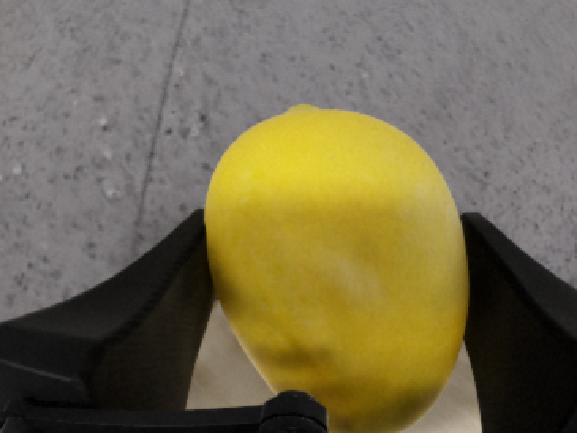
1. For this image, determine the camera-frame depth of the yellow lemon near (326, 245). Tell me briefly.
Estimated at 90 mm.
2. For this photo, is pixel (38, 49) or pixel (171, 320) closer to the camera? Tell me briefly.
Pixel (171, 320), by the look of it.
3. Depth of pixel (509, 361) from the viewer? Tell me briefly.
Close to 82 mm.
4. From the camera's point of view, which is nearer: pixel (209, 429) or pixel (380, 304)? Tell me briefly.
Pixel (209, 429), I think.
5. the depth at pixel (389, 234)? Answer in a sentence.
The camera is 90 mm from pixel (389, 234).
